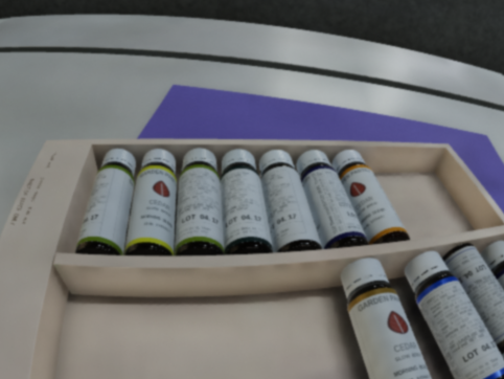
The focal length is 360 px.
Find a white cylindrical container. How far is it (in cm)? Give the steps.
Location: (204, 204)
Edge pixels: (177, 202), (220, 201)
Span in pixels = sqrt((220 - 177)^2 + (202 - 201)^2) = 43 px
Physical span: about 2.2 cm
Depth = focal length * physical span / span in pixels = 360 * 2.2 / 43 = 18.4 cm
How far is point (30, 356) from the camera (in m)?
0.094
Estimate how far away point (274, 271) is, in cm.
15.4
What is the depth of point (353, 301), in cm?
14.8
